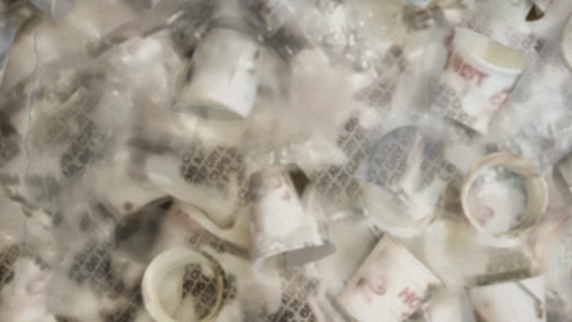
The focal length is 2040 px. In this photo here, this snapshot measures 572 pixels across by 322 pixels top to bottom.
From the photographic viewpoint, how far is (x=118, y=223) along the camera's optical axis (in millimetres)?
1348

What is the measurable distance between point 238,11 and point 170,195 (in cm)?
13.0

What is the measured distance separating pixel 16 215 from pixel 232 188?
5.29 inches

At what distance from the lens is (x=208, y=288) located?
4.376 ft

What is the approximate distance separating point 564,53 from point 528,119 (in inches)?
2.02

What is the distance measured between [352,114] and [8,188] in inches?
8.57

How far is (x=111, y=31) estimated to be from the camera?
1.319 metres

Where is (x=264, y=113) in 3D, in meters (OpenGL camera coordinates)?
(-0.014, 0.030, -1.284)

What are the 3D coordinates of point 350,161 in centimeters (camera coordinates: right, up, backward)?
(4.0, 0.0, -126.9)

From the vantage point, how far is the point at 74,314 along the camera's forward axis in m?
1.336

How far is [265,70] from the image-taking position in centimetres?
131.9

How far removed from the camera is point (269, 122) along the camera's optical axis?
1272 mm

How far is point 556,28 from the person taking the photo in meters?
1.319

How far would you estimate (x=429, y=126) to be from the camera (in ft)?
4.294

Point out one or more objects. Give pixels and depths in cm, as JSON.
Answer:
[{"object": "packaging", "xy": [57, 235], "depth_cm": 126.0}, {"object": "paper cup", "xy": [478, 90], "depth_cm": 127.6}]
